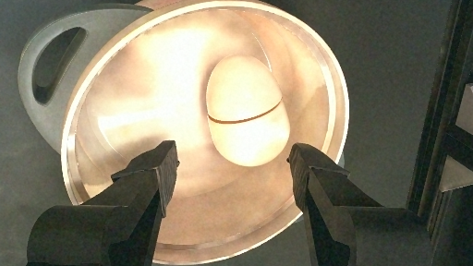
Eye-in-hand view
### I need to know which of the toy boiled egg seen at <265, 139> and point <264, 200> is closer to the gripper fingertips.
The toy boiled egg seen at <265, 139>

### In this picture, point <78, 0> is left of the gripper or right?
Left

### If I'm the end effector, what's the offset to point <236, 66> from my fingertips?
0.1 cm to the right; 3.1 cm up; 2.1 cm forward

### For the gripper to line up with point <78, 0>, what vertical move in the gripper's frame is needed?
5.8 cm up

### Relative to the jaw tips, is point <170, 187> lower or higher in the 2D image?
Lower

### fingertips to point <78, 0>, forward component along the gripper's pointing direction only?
Approximately 2.5 cm

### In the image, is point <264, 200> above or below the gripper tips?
Below

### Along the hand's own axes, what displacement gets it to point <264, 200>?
1.5 cm to the right; 3.6 cm down; 1.3 cm forward

